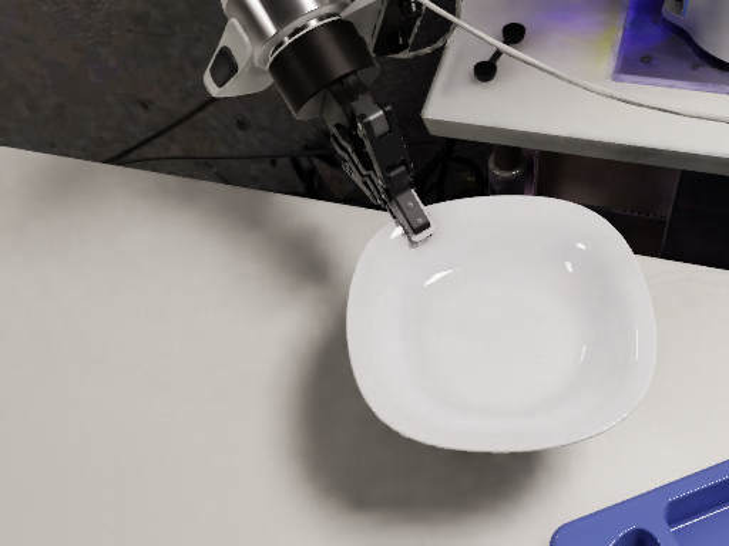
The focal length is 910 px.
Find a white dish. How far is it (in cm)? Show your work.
Pixel: (575, 322)
Opposite edges: (346, 333), (653, 315)
Size in the image = √((653 - 346)² + (333 - 315)²) = 308 px
Actual size ≈ 21.0 cm
Depth = focal length · actual size / size in the image = 910 · 21.0 / 308 = 62.0 cm
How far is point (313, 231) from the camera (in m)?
0.862
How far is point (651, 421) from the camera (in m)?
0.710
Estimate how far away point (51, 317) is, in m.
0.838
